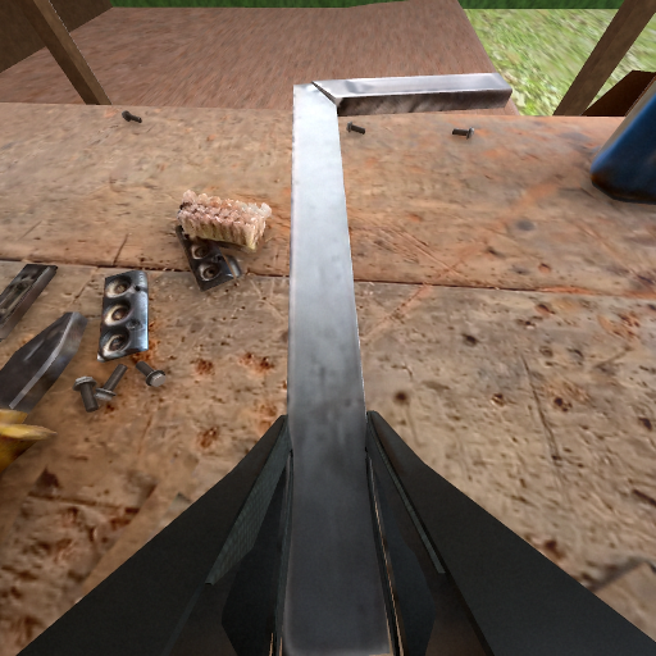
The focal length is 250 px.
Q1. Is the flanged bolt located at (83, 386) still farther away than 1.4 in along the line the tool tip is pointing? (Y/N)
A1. Y

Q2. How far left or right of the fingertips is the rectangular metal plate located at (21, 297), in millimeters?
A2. 272 mm left, approximately.

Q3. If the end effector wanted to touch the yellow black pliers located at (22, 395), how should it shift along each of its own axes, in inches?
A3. In the end effector's own frame, reaching the yellow black pliers located at (22, 395) takes a move of 8.1 in left, 1.5 in down and 2.8 in forward.

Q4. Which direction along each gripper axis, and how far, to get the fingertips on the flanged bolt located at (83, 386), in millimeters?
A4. In the gripper's own frame, the offset from the fingertips to the flanged bolt located at (83, 386) is 175 mm left, 40 mm down and 82 mm forward.

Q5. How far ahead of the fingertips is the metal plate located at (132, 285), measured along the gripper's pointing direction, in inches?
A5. 6.1 in in the pointing direction.

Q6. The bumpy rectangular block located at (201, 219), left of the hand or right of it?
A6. Left, as far as I can tell.

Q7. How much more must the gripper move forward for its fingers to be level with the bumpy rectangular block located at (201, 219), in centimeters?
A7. Approx. 18.2 cm.

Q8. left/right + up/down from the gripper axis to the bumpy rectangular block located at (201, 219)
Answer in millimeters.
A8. To line the gripper up with the bumpy rectangular block located at (201, 219) in its own frame, it should move 111 mm left and 69 mm up.

